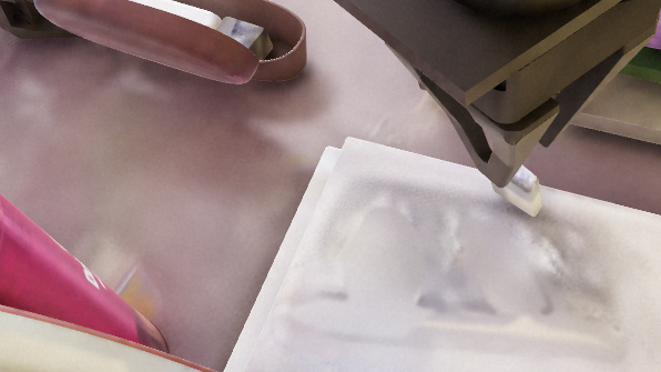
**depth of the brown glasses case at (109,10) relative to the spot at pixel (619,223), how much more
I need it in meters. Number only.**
0.107

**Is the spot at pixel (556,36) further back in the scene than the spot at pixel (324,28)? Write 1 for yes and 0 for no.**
0

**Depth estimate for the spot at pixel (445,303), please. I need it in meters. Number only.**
0.335

